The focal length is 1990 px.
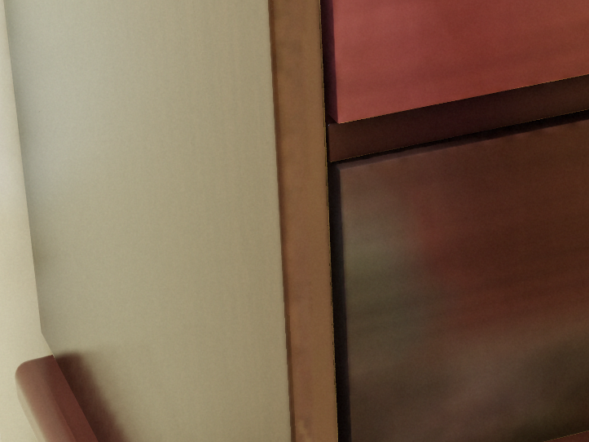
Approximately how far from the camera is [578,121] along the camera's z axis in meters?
0.78

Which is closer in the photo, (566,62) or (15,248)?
(566,62)

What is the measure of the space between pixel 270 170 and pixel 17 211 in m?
0.58

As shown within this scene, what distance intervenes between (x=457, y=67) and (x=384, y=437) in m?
0.16

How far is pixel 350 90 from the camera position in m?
0.74

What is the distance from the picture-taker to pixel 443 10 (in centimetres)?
74.1

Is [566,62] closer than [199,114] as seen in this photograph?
Yes

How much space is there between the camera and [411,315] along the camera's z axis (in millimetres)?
793

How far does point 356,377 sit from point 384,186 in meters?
0.08

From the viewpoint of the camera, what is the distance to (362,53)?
0.74 metres

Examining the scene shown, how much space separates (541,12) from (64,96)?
416 millimetres

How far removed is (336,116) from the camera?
0.74m

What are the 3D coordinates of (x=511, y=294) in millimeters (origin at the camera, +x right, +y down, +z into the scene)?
(88, 30, 806)

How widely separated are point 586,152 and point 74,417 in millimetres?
548

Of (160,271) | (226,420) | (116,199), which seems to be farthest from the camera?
(116,199)

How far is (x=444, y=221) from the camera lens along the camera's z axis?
0.78 m

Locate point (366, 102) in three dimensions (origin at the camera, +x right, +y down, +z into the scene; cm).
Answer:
(2.7, -4.4, 74.6)

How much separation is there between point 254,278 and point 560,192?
127mm

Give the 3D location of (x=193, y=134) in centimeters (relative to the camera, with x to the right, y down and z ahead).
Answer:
(-4.3, -3.7, 85.3)

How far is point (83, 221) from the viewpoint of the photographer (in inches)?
44.39

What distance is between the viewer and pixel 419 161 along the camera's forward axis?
765 millimetres

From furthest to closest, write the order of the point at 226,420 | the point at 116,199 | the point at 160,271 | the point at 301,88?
the point at 116,199, the point at 160,271, the point at 226,420, the point at 301,88

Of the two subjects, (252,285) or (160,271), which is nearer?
(252,285)
